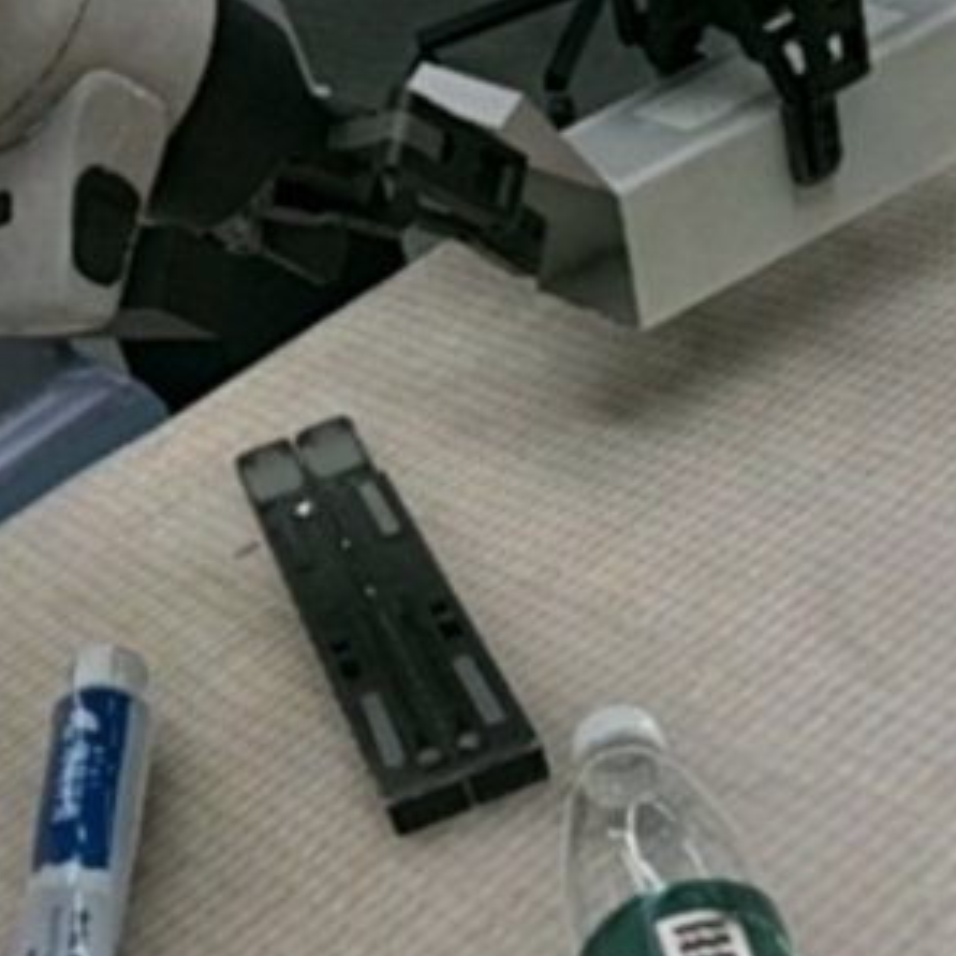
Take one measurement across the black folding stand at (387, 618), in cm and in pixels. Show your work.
Actual size ≈ 6.0 cm
Opposite edges: (315, 651), (453, 589)
Size in pixels = √((453 − 315)² + (651 − 589)²) = 151 px
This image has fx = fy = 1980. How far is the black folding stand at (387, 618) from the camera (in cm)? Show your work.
Depth = focal length × actual size / size in pixels = 1980 × 6.0 / 151 = 78.7 cm
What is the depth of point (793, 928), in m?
0.628
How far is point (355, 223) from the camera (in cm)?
64.0
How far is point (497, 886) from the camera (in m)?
0.677
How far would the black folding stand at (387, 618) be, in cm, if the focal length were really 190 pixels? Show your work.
Depth = focal length × actual size / size in pixels = 190 × 6.0 / 151 = 7.5 cm
